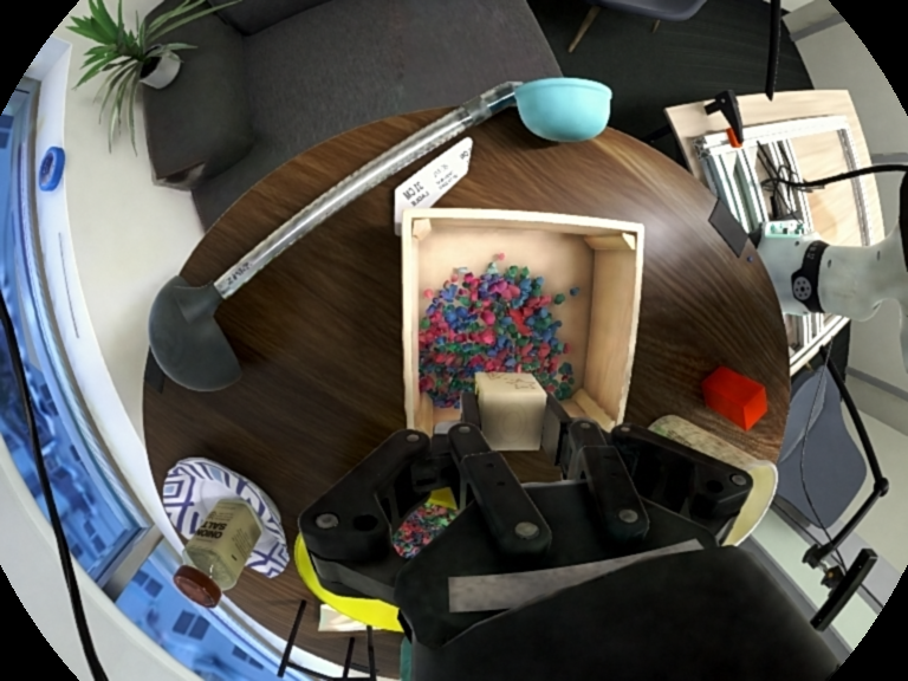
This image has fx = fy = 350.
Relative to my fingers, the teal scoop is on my right.
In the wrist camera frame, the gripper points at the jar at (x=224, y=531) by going down.
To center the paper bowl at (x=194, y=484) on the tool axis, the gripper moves 28 centimetres to the left and 13 centimetres down.
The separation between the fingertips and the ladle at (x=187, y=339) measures 19 centimetres.
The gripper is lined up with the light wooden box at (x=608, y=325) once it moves 8 centimetres to the right and 3 centimetres up.
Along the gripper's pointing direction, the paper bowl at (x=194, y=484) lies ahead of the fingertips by 7 centimetres.
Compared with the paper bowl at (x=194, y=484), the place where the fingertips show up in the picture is higher.
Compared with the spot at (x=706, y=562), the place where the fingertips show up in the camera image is higher.
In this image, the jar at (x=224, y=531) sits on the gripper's left.
